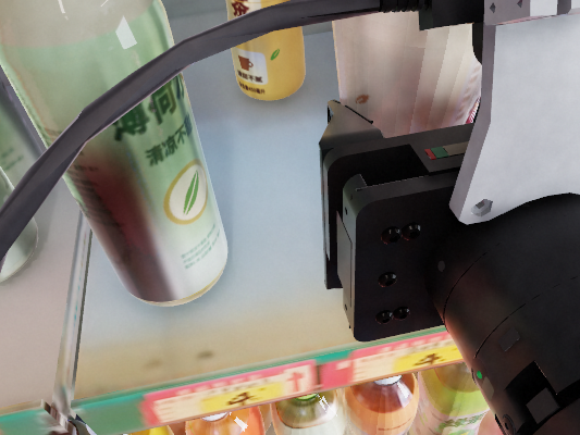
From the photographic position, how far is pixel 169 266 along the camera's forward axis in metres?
0.277

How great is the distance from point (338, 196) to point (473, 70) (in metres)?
0.069

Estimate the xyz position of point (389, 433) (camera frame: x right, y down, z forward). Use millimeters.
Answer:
(84, 182, 427)

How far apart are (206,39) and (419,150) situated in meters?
0.070

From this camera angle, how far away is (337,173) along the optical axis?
0.152 metres

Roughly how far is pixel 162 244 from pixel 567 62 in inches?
8.02

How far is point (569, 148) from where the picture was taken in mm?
124

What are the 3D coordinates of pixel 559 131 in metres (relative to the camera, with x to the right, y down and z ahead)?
(0.064, -0.020, 0.119)

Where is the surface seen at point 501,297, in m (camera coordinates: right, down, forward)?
(0.052, 0.020, 0.126)

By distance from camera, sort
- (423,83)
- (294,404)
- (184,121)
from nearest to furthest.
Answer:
(423,83) → (184,121) → (294,404)

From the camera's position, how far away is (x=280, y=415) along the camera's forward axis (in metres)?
0.416

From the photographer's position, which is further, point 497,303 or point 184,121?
point 184,121

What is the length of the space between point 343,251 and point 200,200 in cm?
12.6

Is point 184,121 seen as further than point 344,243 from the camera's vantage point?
Yes

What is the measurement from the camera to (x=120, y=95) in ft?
0.353

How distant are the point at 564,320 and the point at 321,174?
7.9 cm

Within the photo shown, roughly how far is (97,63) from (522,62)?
0.484 feet

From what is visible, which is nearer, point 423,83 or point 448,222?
point 448,222

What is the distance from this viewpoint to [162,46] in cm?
20.9

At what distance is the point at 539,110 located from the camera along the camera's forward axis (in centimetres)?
11.5

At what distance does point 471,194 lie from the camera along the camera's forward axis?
12.7 centimetres

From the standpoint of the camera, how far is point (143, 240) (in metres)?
0.258

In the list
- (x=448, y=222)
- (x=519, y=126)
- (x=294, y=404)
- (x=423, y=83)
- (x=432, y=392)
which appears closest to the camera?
(x=519, y=126)
